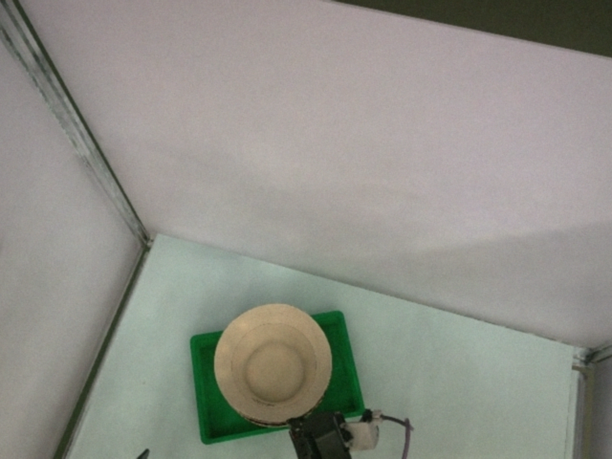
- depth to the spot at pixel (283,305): 126 centimetres
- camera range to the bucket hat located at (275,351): 134 centimetres
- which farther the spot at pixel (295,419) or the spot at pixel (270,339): the spot at pixel (270,339)
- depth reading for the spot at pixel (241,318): 125 centimetres
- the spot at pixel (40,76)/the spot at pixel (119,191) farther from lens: the spot at pixel (119,191)
